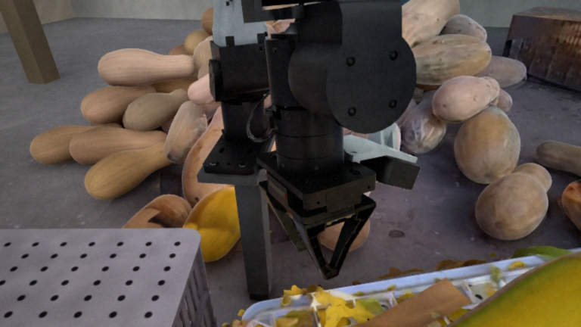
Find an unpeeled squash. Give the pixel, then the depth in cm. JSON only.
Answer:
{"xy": [448, 105], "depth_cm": 101.9}

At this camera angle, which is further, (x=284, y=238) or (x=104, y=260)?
(x=284, y=238)

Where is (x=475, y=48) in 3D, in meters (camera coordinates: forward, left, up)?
(1.104, -0.558, 0.346)

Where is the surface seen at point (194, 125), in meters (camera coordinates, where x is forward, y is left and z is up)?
(1.018, 0.268, 0.106)

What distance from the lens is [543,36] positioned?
154.1 centimetres

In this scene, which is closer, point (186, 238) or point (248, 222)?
point (186, 238)

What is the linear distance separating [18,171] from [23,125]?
14.91 inches

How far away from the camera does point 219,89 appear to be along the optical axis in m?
0.477

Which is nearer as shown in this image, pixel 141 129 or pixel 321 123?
pixel 321 123

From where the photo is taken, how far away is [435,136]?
42.10 inches

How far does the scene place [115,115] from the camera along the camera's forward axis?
3.872 ft

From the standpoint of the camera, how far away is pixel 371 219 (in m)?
0.892

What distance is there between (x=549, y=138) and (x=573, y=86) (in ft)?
1.785

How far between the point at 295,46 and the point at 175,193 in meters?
0.840

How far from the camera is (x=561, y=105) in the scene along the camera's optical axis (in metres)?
1.413

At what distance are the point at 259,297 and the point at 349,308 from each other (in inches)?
14.37

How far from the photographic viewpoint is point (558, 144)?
1008mm

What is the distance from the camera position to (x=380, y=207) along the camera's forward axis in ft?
3.022
